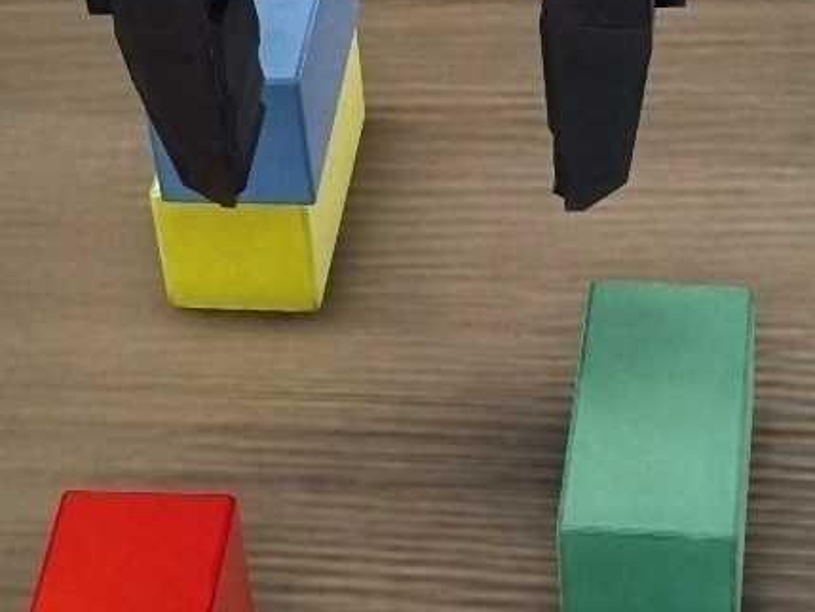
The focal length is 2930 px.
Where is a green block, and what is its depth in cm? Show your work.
Pixel: (679, 430)
Opposite edges: (568, 444), (749, 455)
Apparent size = √((749 − 568)² + (455 − 444)²) = 181 px
Actual size ≈ 3.0 cm
Distance from the camera = focal length × actual size / apparent size = 2930 × 3.0 / 181 = 48.6 cm
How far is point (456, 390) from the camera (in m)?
0.53
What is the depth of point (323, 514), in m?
0.51
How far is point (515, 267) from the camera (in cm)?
55.7
